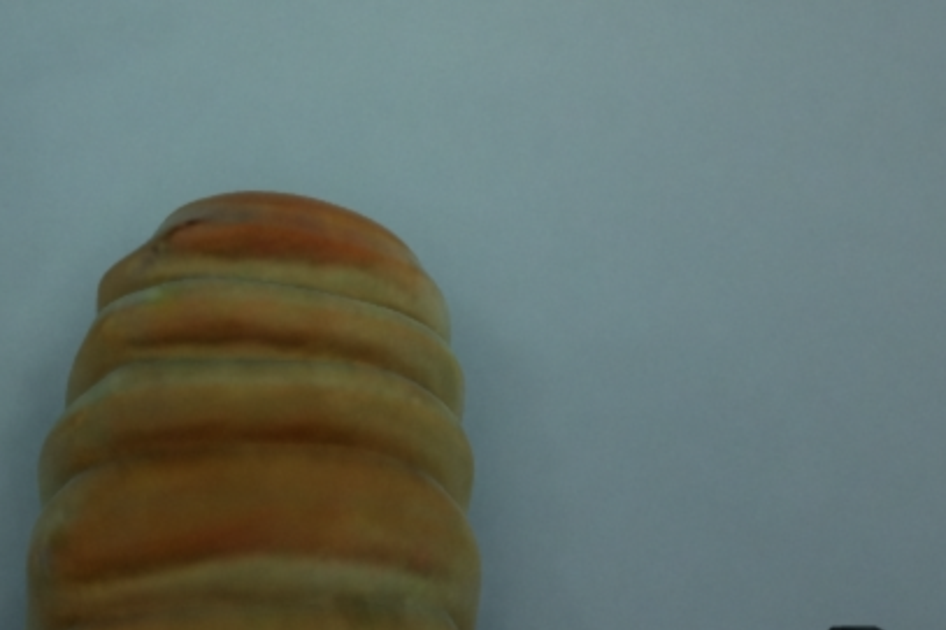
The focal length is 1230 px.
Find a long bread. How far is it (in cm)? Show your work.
Position in the image: (224, 384)
Edges: (26, 550), (478, 550)
Size in pixels = 478 - 26 = 452 px
Actual size ≈ 6.1 cm
Distance from the camera = focal length · actual size / size in pixels = 1230 · 6.1 / 452 = 16.6 cm
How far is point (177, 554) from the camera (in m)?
0.15
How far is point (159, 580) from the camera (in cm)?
15.4
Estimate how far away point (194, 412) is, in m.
0.17
